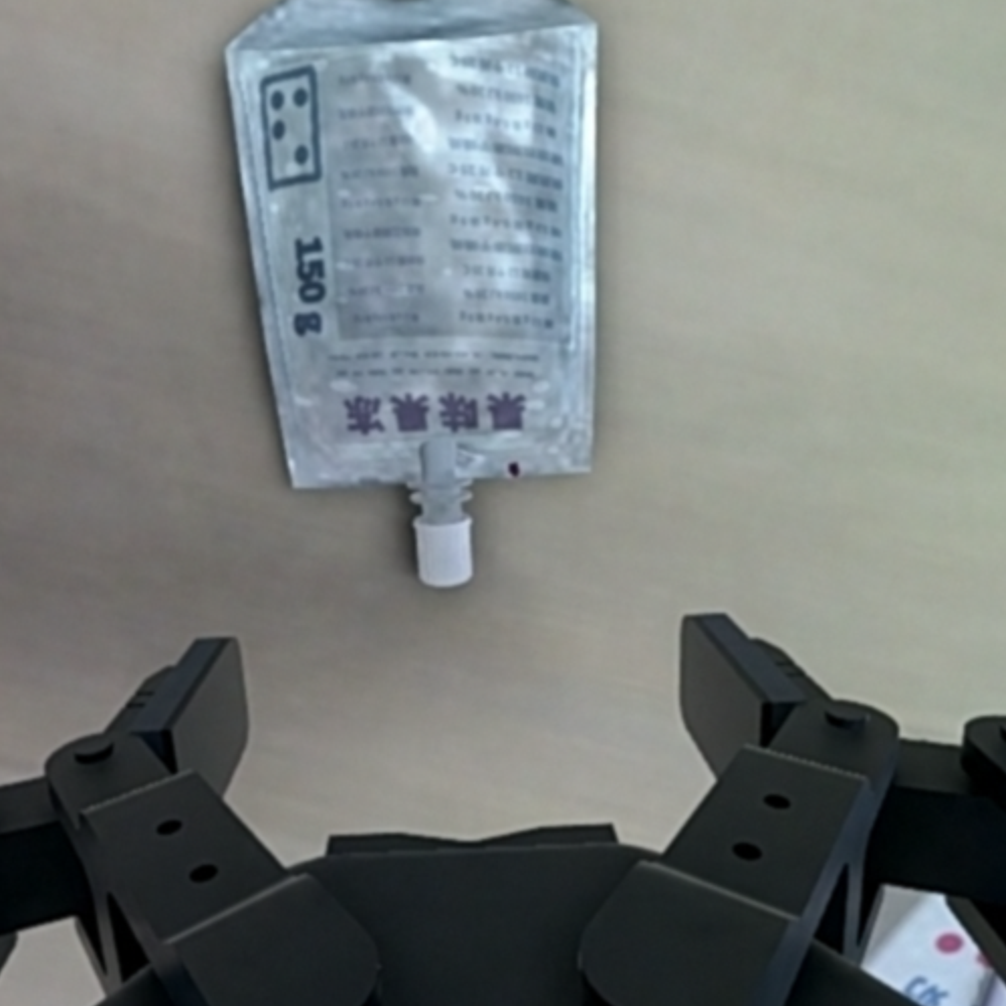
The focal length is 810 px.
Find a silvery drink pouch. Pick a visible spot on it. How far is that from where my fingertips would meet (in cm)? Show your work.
Where the fingertips would meet: pixel (460, 665), depth ~ 15.4 cm
Silvery drink pouch: pixel (434, 200), depth ~ 17.7 cm
Ahead = object depth - fingertip depth = 17.7 - 15.4 = 2.3 cm
Right of the fingertips ~ -0.5 cm
Down from the fingertips ~ -9.7 cm
Straight-line distance = sqrt(ahead**2 + right**2 + down**2) = sqrt(2.3**2 + (-0.5)**2 + (-9.7)**2) = 10.0 cm
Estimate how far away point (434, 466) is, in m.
0.205
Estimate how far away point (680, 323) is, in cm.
20.7
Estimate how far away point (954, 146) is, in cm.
19.6
